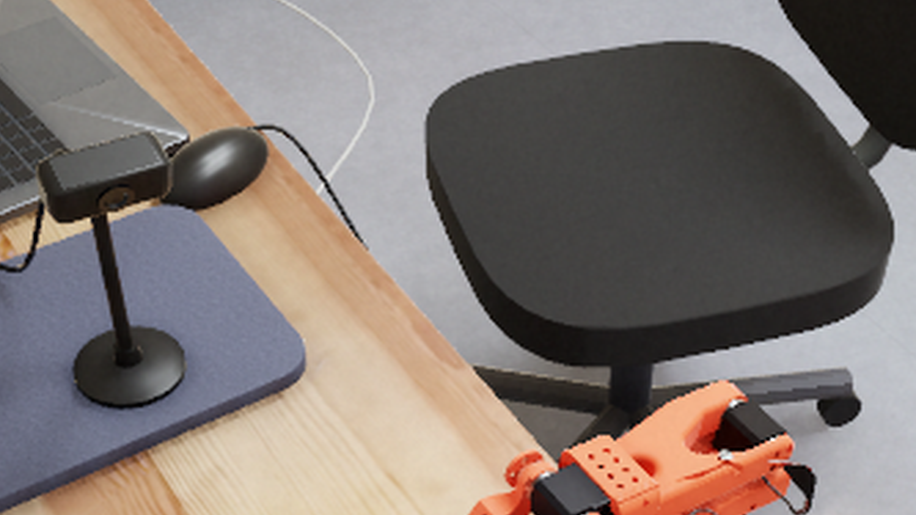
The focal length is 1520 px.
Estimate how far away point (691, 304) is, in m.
1.520
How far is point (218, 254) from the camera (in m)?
1.132
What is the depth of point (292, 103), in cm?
256.8
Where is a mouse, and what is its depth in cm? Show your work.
Pixel: (213, 177)
Edges: (196, 137), (227, 200)
Span in pixels = sqrt((227 - 196)^2 + (200 - 137)^2) = 70 px
Actual span: about 5.5 cm
Depth = focal length * actual span / span in pixels = 1520 * 5.5 / 70 = 119.4 cm
